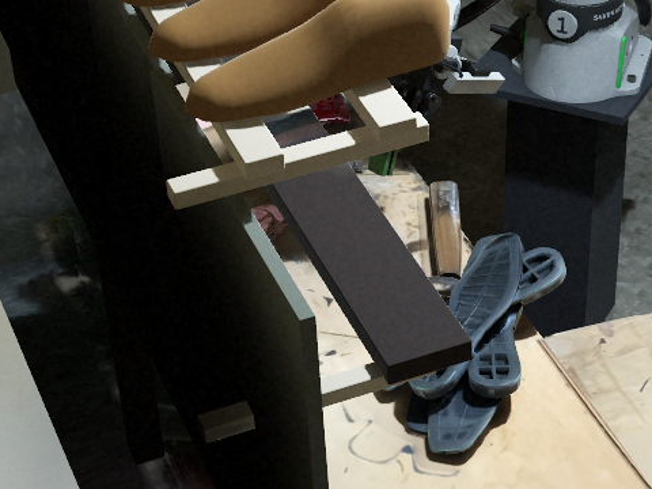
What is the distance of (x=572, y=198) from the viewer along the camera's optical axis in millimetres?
2927

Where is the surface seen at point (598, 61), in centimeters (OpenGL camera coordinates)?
(36.8, 24.7, -277.9)

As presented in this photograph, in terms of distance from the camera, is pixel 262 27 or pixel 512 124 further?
pixel 512 124

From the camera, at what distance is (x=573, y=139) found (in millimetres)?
2875

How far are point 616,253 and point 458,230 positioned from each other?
0.749 m

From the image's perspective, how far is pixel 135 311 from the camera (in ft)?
7.973

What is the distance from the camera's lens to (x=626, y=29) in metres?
2.795

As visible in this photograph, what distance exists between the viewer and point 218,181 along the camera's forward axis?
5.562 ft

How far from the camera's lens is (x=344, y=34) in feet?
5.672

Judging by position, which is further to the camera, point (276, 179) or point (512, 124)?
point (512, 124)

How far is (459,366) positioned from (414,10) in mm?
534

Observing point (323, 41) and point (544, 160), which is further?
point (544, 160)

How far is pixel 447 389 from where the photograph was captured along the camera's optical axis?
215.7 centimetres

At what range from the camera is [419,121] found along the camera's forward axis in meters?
1.746

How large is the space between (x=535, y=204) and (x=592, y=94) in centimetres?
23.0

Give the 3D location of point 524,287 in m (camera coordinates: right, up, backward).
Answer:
(0.218, -0.047, -2.250)

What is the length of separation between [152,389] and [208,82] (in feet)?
3.928

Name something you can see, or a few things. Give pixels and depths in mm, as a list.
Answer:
- shoe sole (499, 291): 2233 mm
